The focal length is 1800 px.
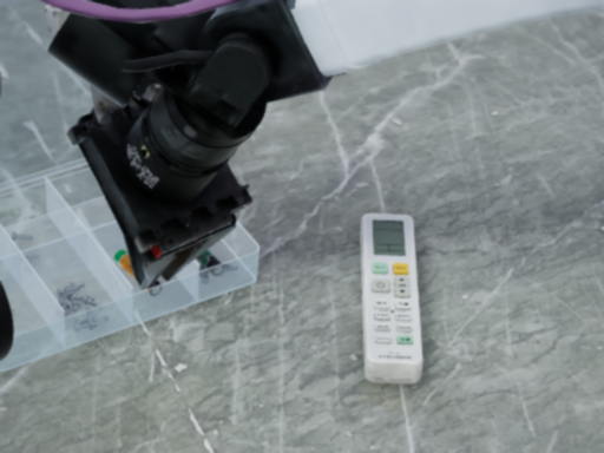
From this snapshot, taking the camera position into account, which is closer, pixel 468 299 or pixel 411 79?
pixel 468 299

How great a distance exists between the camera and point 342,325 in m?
1.182

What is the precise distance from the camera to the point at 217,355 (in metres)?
1.153

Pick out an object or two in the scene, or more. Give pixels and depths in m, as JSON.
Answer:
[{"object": "white remote control", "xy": [380, 286], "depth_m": 1.181}]

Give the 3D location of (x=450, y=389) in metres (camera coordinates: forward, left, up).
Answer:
(1.139, -0.094, -0.103)

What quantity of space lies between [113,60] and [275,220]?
11.31 inches

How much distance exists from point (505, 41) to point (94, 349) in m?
0.483

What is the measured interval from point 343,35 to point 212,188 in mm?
203

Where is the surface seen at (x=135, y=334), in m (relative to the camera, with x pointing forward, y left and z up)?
(1.165, 0.108, -0.070)

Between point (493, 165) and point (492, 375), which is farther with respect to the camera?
point (493, 165)

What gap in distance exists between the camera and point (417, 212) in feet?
4.193

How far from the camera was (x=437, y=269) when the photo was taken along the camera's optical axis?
123.0cm

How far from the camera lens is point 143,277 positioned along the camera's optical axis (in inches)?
46.19

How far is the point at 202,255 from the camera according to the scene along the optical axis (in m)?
1.208

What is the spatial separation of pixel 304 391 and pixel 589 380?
0.183 metres

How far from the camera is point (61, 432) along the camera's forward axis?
1.094 meters

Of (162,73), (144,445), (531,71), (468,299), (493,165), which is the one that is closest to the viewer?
(162,73)

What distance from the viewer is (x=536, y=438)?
1.109 m
